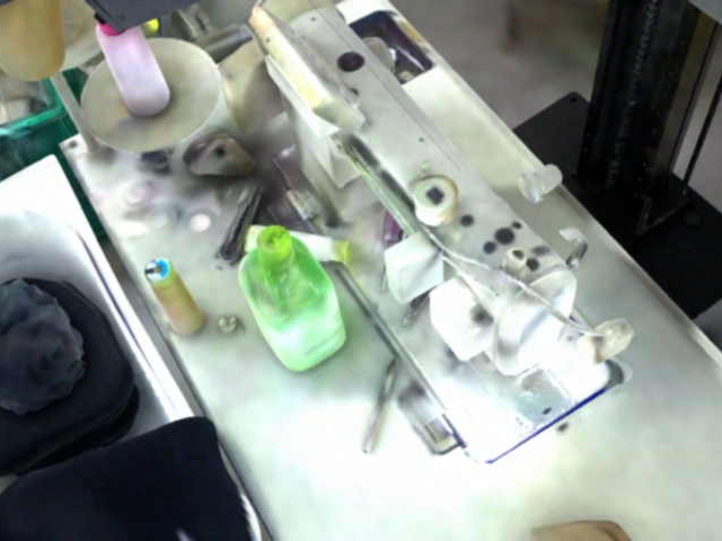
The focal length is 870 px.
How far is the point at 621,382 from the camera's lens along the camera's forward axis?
37.16 inches

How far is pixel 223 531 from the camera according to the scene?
0.890m

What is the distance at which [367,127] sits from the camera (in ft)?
2.875

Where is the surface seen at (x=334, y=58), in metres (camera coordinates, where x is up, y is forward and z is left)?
(0.227, 0.931, 0.028)

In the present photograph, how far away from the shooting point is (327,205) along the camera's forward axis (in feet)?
3.607

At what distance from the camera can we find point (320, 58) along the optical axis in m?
0.915

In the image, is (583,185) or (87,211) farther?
(87,211)

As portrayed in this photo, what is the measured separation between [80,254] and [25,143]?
0.712m

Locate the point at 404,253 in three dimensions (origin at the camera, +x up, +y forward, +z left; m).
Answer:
(0.016, 0.801, -0.040)

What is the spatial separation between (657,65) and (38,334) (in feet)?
3.078

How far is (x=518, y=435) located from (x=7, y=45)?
24.48 inches

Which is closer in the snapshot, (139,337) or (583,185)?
(139,337)

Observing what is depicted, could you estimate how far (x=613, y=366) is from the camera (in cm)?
95.3

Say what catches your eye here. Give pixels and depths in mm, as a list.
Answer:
- dark cloth (32, 337): 1102 mm
- green plastic bottle (284, 301): 865 mm
- black folded cloth (51, 428): 1105 mm
- tan thread spool (187, 313): 990 mm

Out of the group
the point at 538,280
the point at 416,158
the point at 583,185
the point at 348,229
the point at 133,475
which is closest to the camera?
the point at 538,280

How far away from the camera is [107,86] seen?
0.827 m

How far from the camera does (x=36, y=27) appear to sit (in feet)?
1.876

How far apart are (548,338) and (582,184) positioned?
0.775 metres
